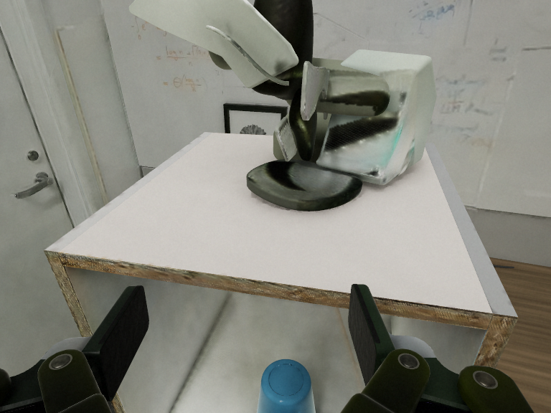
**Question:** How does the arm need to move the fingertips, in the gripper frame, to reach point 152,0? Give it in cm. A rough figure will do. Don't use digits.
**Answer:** Eight centimetres left / fourteen centimetres up / sixteen centimetres forward.

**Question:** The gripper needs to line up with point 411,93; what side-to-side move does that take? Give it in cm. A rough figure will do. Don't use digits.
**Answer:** Twelve centimetres right.

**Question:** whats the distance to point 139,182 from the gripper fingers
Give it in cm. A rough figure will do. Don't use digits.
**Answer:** Twenty-four centimetres.

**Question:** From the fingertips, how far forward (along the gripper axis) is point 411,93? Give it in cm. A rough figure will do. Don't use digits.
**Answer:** Fifteen centimetres.

